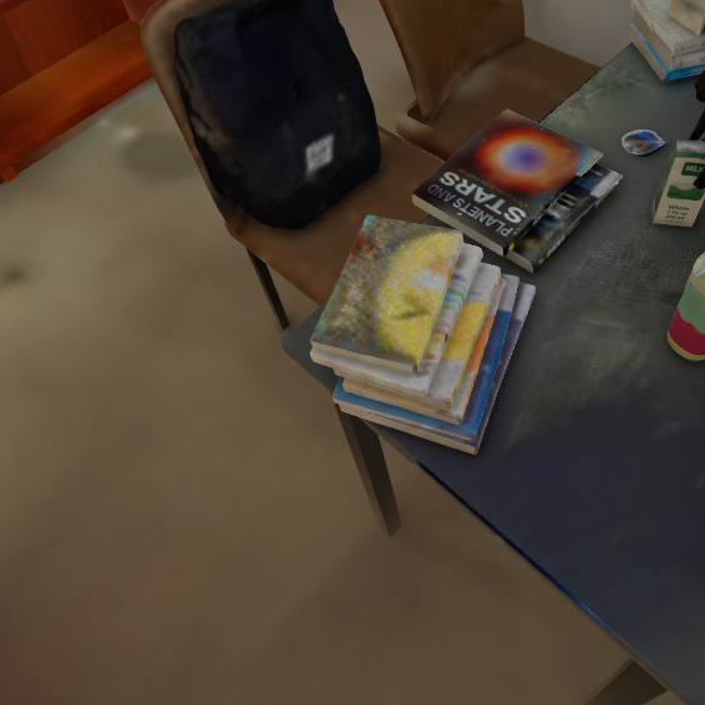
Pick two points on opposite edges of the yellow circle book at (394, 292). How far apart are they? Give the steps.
True size ~ 13.1 cm
Edges: (341, 273), (439, 309)
Size in the image = sqrt((439 - 341)**2 + (309 - 273)**2) = 104 px
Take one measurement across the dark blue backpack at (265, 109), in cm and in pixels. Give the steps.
True size ~ 35.6 cm
Edges: (194, 140), (360, 69)
Size in the image = sqrt((360 - 194)**2 + (140 - 69)**2) = 181 px
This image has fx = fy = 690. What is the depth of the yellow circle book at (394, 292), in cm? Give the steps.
Depth = focal length * true size / size in the image = 690 * 13.1 / 104 = 86.9 cm
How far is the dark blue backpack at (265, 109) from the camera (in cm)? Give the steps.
Depth = focal length * true size / size in the image = 690 * 35.6 / 181 = 135.7 cm
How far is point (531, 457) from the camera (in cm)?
80.4
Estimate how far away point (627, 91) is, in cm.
115.2
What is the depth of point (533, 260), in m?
0.938
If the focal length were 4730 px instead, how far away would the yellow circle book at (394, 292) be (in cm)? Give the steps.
Depth = focal length * true size / size in the image = 4730 * 13.1 / 104 = 595.8 cm
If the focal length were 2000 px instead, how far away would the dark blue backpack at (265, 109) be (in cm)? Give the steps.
Depth = focal length * true size / size in the image = 2000 * 35.6 / 181 = 393.4 cm
